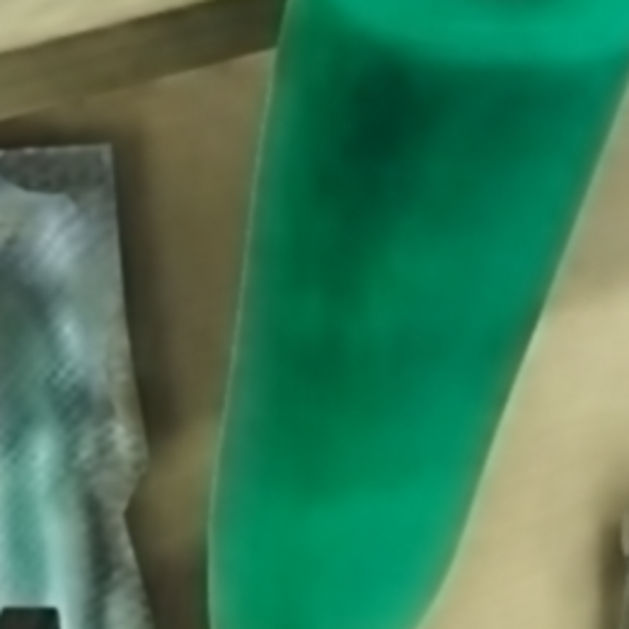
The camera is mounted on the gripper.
> Is it the green squeeze bottle seen at (378, 310) or the point at (482, 35) that's closer to the camera?
the point at (482, 35)
> Is it the point at (68, 255) or the point at (509, 15) that's closer to the camera?
the point at (509, 15)
> Is it the point at (52, 414) or the point at (97, 35) that's closer to the camera?
the point at (97, 35)
> Estimate the camera's range to the point at (22, 426).
12.9 in
> Please tell me the depth of the point at (233, 146) as seen from the camera.
14.0 in
